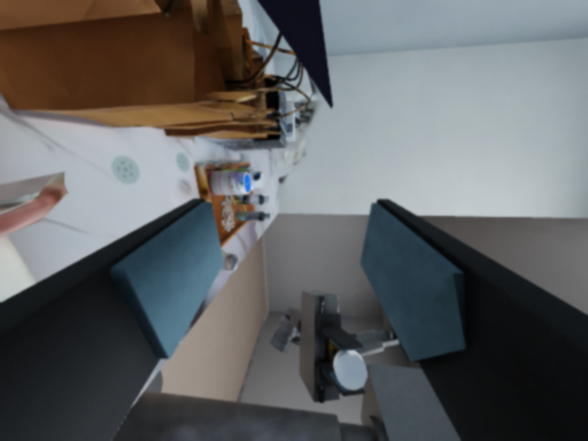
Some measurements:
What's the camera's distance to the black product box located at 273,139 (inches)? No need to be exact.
16 inches.

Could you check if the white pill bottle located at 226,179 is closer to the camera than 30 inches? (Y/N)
Y.

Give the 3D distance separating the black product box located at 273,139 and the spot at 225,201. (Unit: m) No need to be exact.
Estimated: 0.20 metres.

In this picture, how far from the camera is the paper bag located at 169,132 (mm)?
293 millimetres from the camera.

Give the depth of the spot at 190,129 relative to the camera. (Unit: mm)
Its depth is about 286 millimetres.

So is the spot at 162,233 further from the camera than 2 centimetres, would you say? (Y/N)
Y.

